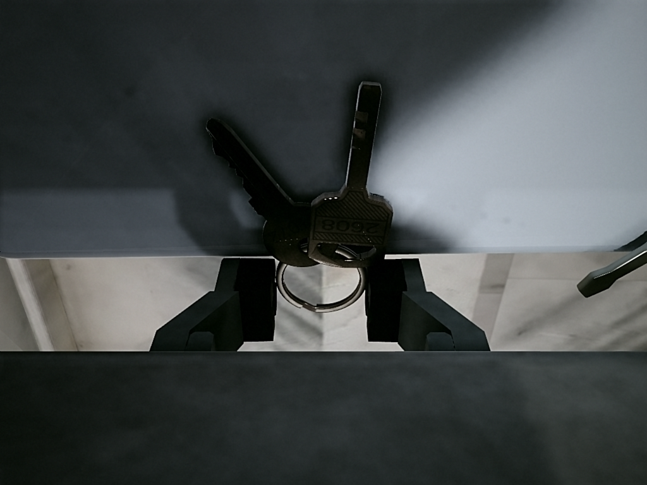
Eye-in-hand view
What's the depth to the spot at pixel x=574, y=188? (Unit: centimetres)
approx. 15 centimetres

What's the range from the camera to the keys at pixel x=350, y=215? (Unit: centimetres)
approx. 15 centimetres

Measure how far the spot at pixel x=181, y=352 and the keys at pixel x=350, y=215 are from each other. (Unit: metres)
approx. 0.05 metres

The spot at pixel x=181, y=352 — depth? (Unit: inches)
approx. 5 inches

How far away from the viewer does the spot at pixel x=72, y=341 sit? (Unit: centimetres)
approx. 125 centimetres

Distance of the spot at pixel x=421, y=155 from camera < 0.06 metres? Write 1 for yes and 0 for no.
0

